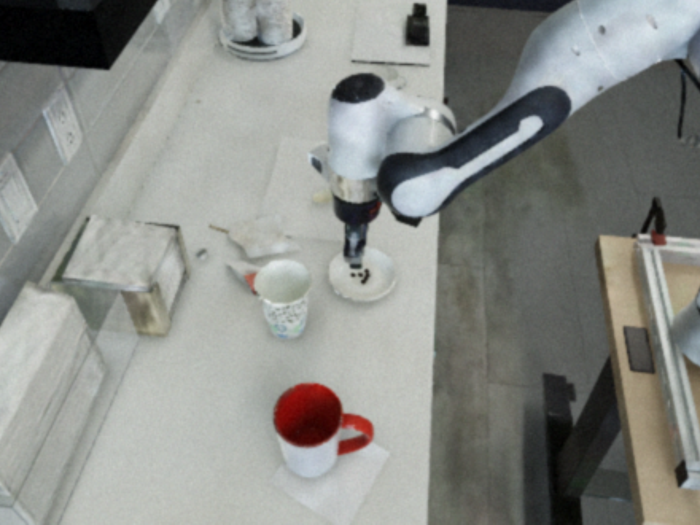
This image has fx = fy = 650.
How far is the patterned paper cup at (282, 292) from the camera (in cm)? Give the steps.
Physical size: about 12.9 cm
Edge pixels: (282, 259), (282, 338)
Apparent size = 338 - 259 = 79 px
Depth = focal length * physical size / apparent size = 650 * 12.9 / 79 = 106.1 cm
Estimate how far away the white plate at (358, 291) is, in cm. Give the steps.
Physical size: about 11.9 cm
Edge pixels: (327, 273), (396, 273)
Apparent size = 396 - 327 = 69 px
Depth = focal length * physical size / apparent size = 650 * 11.9 / 69 = 112.1 cm
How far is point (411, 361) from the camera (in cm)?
101.8
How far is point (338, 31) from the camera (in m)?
1.720
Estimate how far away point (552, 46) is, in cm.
72.8
